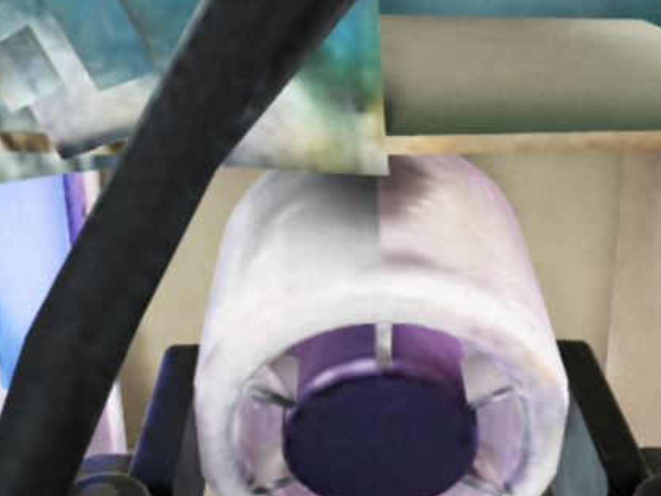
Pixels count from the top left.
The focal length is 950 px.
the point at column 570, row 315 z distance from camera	24 cm.
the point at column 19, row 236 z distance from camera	20 cm.
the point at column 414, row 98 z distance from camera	16 cm.
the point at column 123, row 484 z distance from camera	12 cm.
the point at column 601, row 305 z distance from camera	24 cm.
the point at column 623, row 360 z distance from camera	24 cm.
